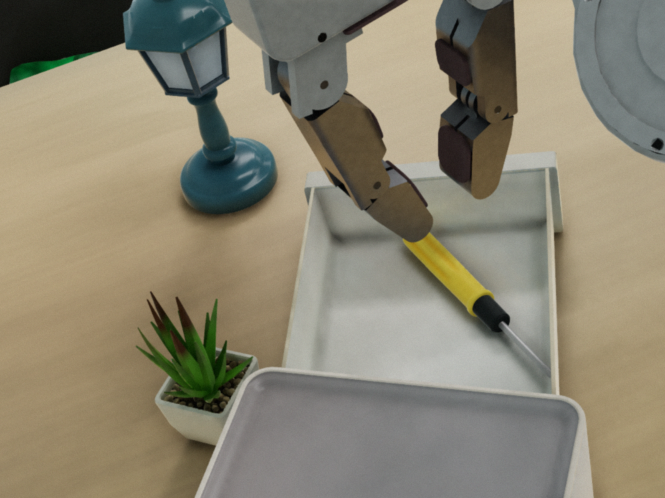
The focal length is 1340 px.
Question: Would the small green plant at x=196, y=385 be farther from the viewpoint than the teal lamp at x=247, y=166? Reply YES or NO.
Answer: NO

Question: The yellow handled screwdriver at x=437, y=253 or pixel x=402, y=234: which one is farther away from the camera? Tell me briefly.
Answer: That's the yellow handled screwdriver at x=437, y=253.

Question: the depth at pixel x=268, y=132 (cm)? Round it. Tell me briefly.
Answer: Around 110 cm.

Question: Estimate, in the real 3D scene, the distance from the teal lamp at x=247, y=166 to the yellow handled screwdriver at x=437, y=253. (Unit: cm) Round it. Tell me briefly.
Answer: Around 19 cm.

Question: What is the distance between pixel x=268, y=132 and the small green plant at x=196, y=385, measured point to point (cm)? Round it. Tell me briefly.
Answer: Roughly 33 cm.

